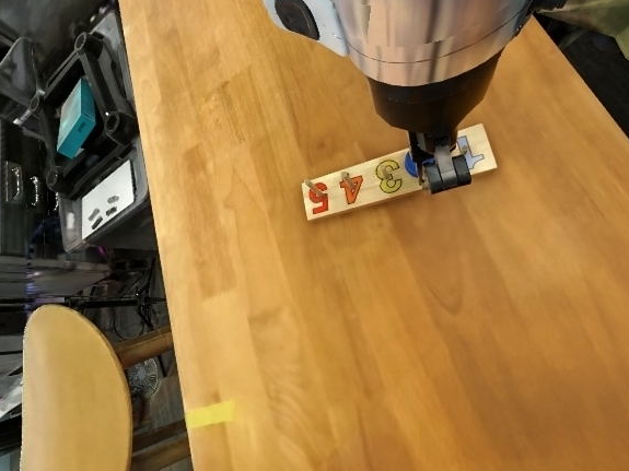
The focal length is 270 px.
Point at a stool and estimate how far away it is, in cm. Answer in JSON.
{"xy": [65, 395], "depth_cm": 46.7}
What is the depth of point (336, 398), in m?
0.321
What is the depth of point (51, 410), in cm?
47.9
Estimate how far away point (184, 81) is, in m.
0.518
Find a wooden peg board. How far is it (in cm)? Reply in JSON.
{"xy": [380, 189], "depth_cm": 32.5}
